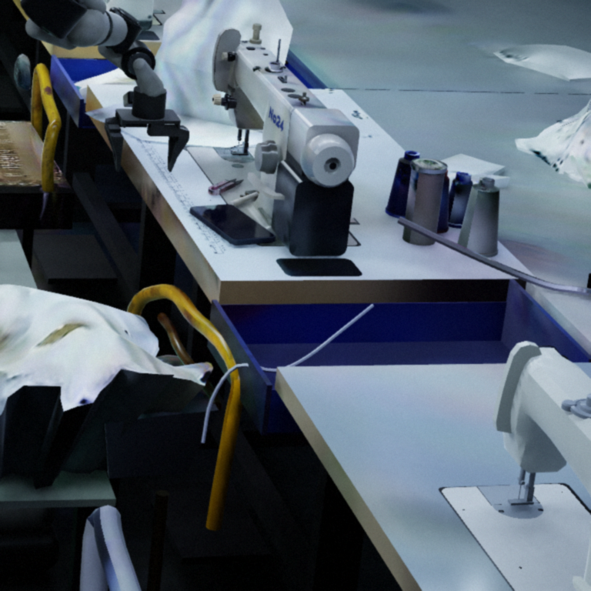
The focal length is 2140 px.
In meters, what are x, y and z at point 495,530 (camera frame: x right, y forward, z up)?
(0.246, 2.640, -0.290)

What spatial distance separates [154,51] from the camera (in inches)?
182.88

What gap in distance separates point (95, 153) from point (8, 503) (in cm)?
259.0

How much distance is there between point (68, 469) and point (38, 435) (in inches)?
4.41

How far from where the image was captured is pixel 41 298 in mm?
3447

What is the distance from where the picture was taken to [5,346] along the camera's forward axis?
3337 millimetres

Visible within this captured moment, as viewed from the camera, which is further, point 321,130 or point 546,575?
point 321,130

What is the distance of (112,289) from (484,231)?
1.935 metres

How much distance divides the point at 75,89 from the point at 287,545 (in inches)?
42.51

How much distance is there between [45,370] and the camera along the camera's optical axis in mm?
3190

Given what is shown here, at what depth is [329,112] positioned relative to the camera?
347.8 cm

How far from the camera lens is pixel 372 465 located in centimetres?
277.6

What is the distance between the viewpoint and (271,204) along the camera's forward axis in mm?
3602

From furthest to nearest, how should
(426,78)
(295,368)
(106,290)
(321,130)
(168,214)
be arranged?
(106,290) > (426,78) > (168,214) > (321,130) > (295,368)

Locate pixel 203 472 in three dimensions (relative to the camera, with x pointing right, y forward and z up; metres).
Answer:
(-0.190, 4.430, -0.365)

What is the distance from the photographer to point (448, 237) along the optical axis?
11.958 ft

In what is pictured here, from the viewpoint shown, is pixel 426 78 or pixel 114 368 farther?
pixel 426 78

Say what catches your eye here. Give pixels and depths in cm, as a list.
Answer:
- grey thread cone [478, 228]: 355.4 cm
- grey thread reel [432, 174]: 354.1 cm
- black phone [239, 224]: 355.6 cm
- sewing machine hand wheel [334, 168]: 340.4 cm
